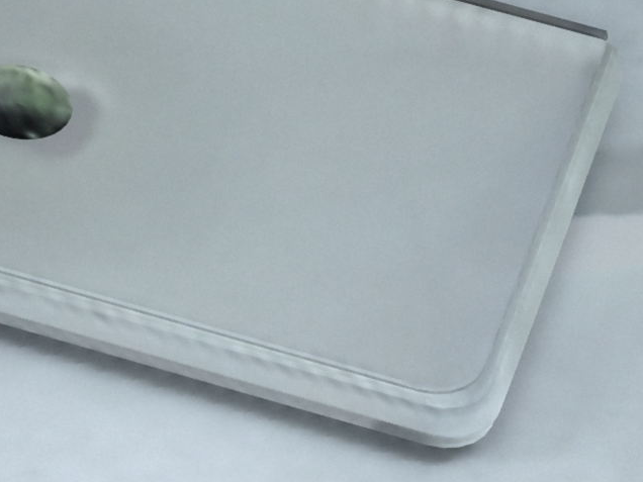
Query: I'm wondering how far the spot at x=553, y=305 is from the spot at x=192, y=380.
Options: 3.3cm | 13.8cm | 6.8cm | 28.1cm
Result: 6.8cm
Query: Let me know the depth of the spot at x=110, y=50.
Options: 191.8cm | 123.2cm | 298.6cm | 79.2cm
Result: 79.2cm
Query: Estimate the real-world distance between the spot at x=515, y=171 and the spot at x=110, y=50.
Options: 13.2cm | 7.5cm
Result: 7.5cm
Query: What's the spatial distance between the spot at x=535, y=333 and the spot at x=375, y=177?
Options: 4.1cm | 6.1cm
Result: 4.1cm
